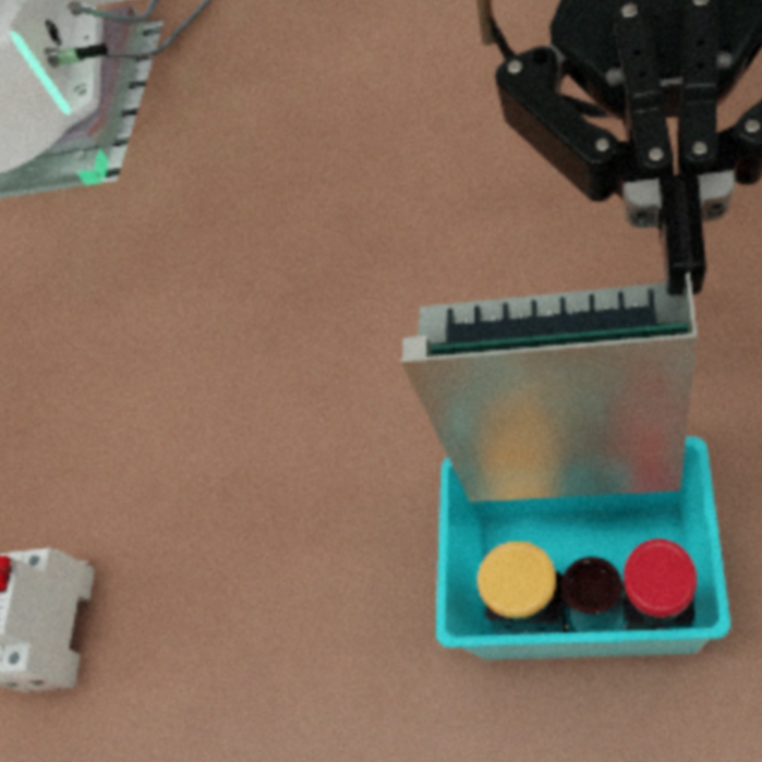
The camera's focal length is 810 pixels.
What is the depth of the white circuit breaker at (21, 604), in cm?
49.9
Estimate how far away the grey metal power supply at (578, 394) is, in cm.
30.5
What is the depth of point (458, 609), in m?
0.444
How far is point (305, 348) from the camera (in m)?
0.613
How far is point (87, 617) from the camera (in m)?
0.546
